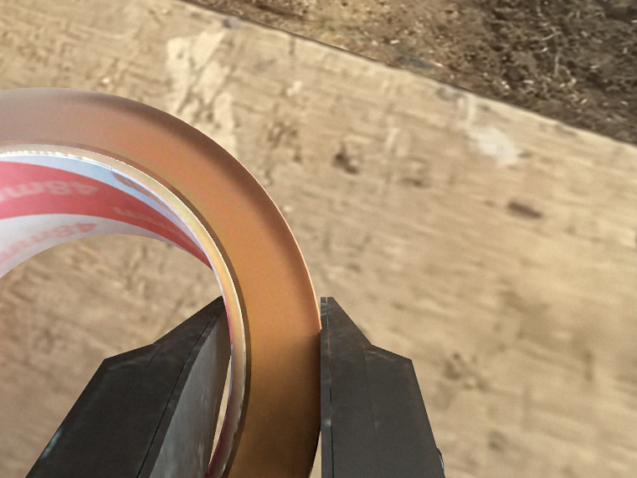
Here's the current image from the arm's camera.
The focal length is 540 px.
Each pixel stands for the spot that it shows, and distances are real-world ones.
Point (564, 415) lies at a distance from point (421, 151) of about 0.11 m.
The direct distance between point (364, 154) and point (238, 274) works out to 0.14 m.
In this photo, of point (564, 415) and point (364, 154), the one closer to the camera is point (564, 415).
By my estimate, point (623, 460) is 0.18 m from the camera.
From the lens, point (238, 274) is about 0.09 m away.
